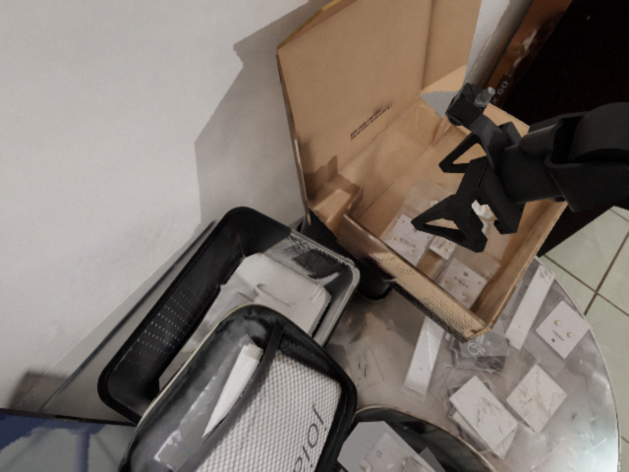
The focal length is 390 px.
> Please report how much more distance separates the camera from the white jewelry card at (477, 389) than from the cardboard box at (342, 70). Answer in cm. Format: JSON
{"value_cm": 9.9}
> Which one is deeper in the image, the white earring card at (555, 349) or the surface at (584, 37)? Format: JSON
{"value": "surface at (584, 37)"}
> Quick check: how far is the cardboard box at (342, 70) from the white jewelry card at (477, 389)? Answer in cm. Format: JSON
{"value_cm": 47.4}
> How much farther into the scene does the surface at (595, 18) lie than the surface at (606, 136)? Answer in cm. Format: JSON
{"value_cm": 66.9}
